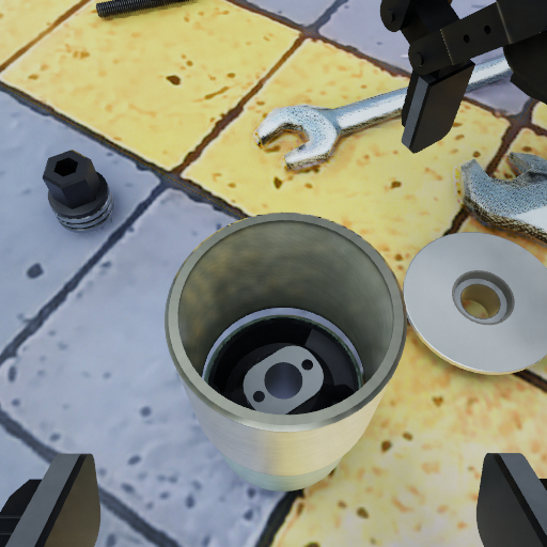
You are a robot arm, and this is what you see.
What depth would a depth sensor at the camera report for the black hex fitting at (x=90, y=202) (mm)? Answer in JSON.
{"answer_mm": 310}
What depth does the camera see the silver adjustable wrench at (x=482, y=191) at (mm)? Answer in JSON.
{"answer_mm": 321}
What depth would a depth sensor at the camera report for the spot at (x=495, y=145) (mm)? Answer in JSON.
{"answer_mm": 353}
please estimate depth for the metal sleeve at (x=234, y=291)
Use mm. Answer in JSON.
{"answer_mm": 209}
